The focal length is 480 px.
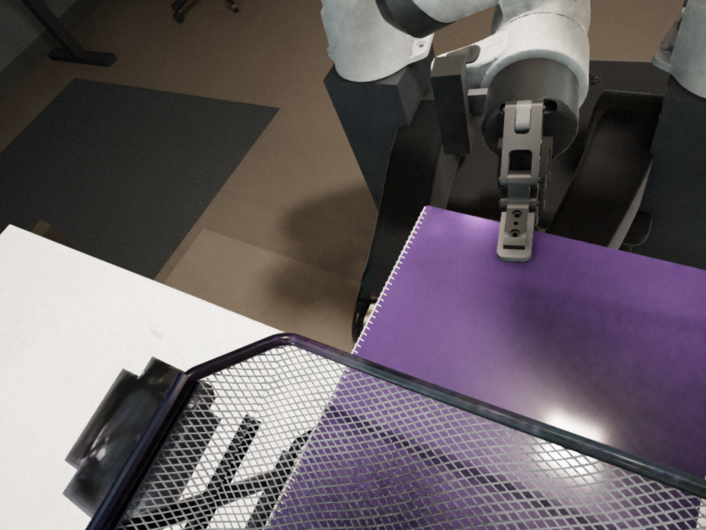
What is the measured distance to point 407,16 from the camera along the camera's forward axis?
43.2cm

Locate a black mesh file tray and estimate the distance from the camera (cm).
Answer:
(202, 502), 25.2 cm

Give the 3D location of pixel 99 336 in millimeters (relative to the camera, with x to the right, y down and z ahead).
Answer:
(-294, 83, 553)

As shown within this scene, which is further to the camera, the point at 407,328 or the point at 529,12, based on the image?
the point at 529,12

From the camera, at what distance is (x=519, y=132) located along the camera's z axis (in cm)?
32.7

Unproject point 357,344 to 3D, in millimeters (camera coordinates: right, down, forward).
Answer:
(3, 54, 325)

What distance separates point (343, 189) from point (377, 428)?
1.349 metres

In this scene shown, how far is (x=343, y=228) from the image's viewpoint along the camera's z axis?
1.504 meters

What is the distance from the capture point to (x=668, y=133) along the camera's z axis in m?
0.613

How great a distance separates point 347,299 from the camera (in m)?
1.363

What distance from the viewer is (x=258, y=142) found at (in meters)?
1.863

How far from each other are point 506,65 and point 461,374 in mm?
260

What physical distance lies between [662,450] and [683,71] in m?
0.517

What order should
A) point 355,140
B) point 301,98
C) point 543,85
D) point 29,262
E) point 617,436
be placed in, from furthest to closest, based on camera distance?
point 301,98 > point 355,140 > point 29,262 > point 543,85 > point 617,436

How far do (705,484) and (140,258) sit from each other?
5.835 feet

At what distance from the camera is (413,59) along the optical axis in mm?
754

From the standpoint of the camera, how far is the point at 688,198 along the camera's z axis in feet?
2.252
